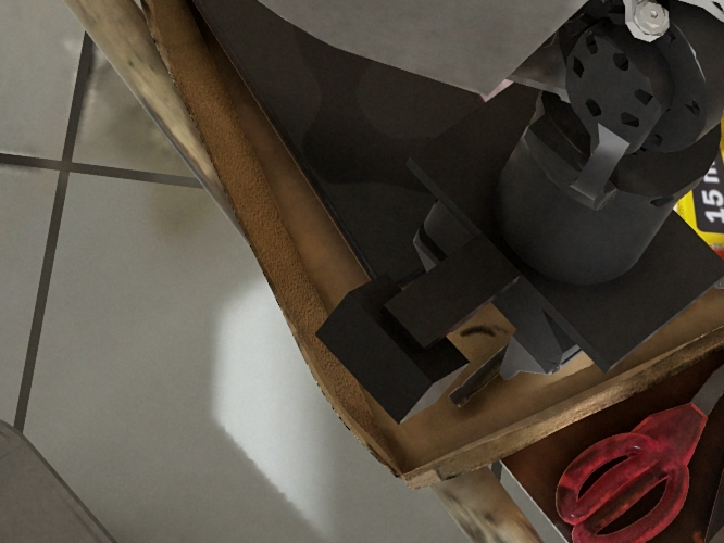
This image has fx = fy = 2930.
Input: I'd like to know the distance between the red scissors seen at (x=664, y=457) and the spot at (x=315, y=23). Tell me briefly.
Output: Just about 0.286 metres.
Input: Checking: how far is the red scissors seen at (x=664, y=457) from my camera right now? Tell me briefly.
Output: Its depth is about 1.119 metres.
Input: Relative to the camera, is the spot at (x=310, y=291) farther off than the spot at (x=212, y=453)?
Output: no
